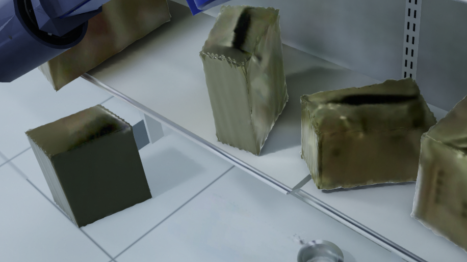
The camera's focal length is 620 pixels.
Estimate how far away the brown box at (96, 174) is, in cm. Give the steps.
True span ≈ 31.0 cm
Edge pixels: (71, 114), (113, 213)
Span in the image = √((113 - 71)² + (213 - 114)²) = 108 px
Depth = focal length × true span / span in the image = 620 × 31.0 / 108 = 178.0 cm
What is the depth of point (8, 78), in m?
0.52
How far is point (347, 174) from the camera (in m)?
0.92
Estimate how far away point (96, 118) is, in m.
1.68
